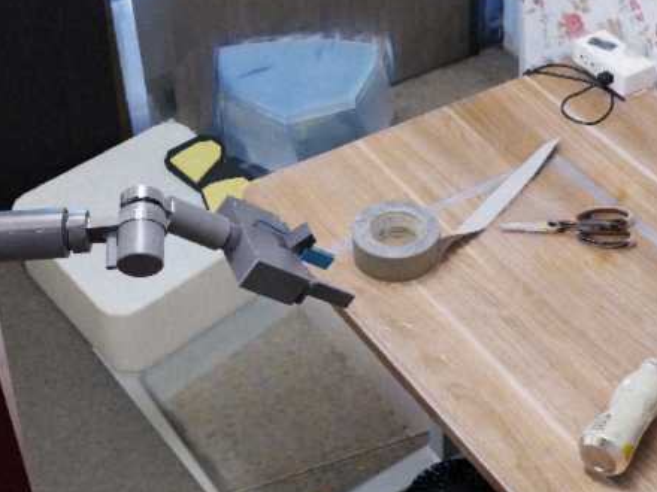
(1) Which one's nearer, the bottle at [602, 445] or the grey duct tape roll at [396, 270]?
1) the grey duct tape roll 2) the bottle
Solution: 2
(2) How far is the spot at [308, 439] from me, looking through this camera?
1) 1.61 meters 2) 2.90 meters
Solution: 2
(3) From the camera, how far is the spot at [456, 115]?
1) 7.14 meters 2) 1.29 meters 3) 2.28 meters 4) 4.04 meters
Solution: 3
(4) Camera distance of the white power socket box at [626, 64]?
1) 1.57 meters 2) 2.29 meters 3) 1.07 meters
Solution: 2
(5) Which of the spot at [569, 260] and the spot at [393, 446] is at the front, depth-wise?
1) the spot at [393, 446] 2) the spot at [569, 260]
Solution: 2
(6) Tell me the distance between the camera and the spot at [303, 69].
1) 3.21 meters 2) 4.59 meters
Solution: 1
